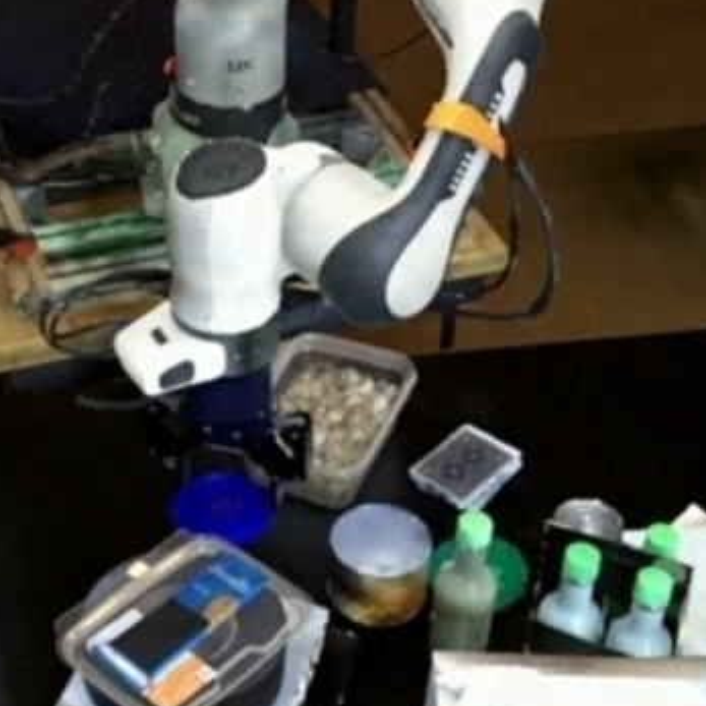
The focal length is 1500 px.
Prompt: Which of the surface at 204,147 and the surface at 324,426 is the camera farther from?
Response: The surface at 324,426.

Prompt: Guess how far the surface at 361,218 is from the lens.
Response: 1119 mm.

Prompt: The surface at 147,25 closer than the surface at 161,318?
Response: No.

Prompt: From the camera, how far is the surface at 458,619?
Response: 1207 mm.

